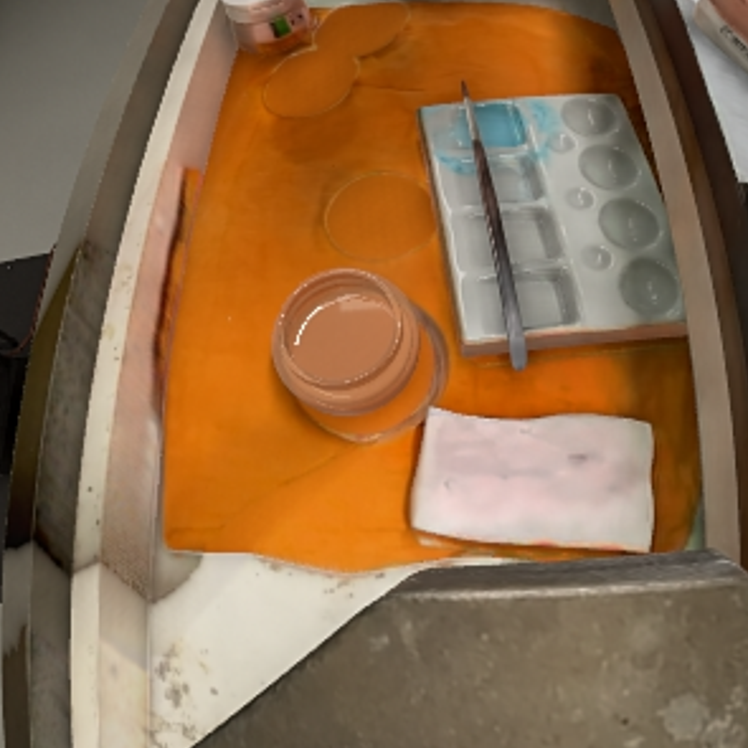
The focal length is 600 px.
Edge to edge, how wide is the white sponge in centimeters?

6.2

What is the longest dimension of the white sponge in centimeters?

11.8

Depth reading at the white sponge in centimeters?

28.5

